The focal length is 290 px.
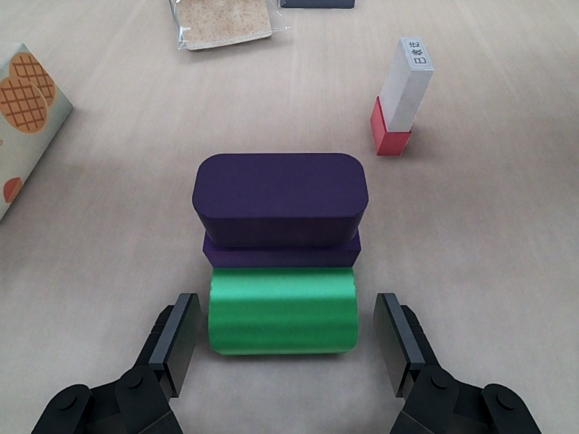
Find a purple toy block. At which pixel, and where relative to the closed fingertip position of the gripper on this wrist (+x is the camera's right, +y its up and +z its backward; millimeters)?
[307, 210], offset (7, 42, 51)

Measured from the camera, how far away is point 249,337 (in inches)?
4.69

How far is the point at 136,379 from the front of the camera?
95 millimetres

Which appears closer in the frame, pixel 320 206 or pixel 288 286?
pixel 320 206

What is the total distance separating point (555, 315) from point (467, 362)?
58 mm

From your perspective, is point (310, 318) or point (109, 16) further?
point (109, 16)

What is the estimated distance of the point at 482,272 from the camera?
16.6 cm

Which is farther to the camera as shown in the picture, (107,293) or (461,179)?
(461,179)

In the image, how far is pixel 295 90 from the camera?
0.821 feet

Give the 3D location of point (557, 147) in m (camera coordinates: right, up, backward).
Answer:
(0.200, 0.052, -0.215)

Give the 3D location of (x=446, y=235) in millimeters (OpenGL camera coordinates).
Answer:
(97, -11, -178)

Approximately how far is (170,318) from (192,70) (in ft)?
0.762

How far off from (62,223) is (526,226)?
0.959ft

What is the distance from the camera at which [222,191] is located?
9.8 cm

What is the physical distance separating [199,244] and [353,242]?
0.101 m

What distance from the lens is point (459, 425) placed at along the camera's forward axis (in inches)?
3.68

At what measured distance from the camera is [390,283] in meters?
0.162

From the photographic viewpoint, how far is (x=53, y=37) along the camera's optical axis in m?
0.294
